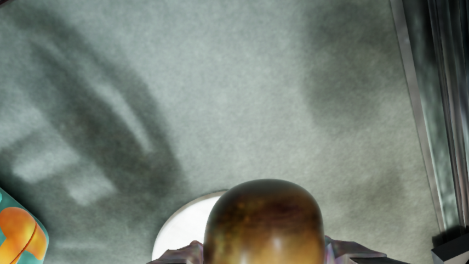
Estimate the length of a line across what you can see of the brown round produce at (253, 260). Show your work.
True span: about 4.1 cm
Endpoints: (203, 260), (324, 260)
Span in pixels = 324 - 203 = 121 px
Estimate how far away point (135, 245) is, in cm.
27.3
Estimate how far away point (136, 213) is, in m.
0.260
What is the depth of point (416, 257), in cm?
32.2
